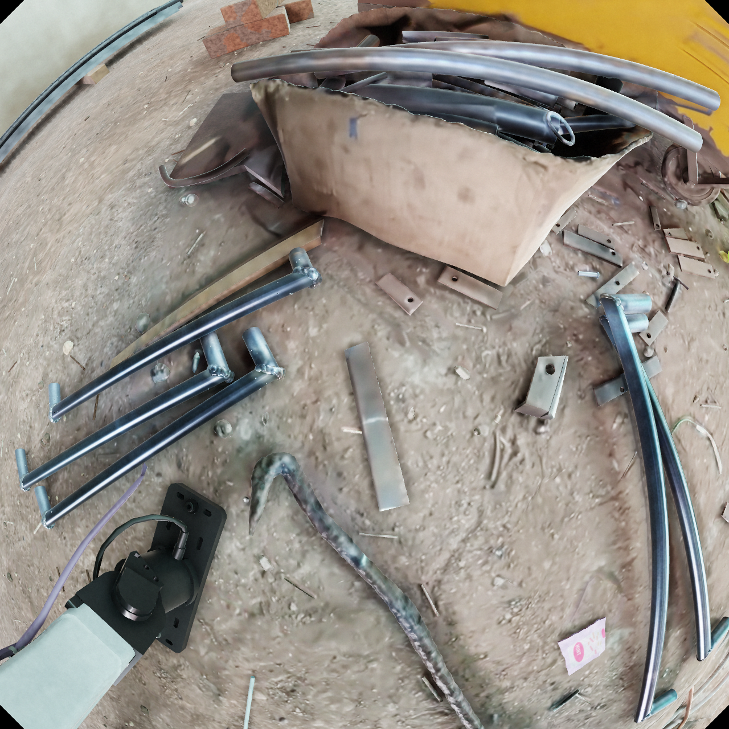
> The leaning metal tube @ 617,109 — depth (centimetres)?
19.8 centimetres
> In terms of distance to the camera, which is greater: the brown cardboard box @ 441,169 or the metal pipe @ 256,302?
the metal pipe
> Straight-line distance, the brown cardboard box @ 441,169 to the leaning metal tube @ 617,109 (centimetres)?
21.0 centimetres
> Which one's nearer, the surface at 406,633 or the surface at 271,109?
the surface at 406,633
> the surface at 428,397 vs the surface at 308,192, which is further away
the surface at 308,192
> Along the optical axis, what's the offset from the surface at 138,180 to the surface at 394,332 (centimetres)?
-14.2 centimetres
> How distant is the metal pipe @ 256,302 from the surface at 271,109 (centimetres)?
21.3 centimetres
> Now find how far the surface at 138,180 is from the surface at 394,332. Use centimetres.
54.7 centimetres
